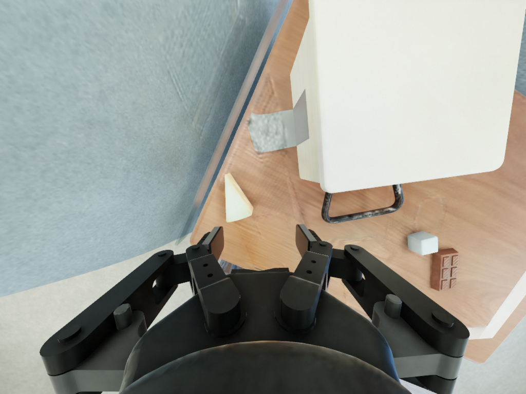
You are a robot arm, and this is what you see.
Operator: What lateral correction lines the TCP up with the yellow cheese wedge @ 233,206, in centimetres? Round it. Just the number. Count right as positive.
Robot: -3
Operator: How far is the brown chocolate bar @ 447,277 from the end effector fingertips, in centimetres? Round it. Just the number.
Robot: 32
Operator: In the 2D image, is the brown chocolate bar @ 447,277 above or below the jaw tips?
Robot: below
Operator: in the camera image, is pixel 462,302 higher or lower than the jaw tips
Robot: lower
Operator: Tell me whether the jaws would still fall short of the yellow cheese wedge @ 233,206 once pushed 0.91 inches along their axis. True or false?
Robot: true
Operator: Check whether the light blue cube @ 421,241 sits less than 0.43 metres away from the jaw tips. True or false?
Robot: true
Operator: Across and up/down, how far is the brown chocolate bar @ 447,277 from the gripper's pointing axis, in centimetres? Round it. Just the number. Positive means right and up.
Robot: 29, -11
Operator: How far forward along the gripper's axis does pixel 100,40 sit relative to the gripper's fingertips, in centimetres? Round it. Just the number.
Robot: 1
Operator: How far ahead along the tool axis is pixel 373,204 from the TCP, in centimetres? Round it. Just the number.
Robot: 8
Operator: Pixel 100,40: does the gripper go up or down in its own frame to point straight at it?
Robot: up
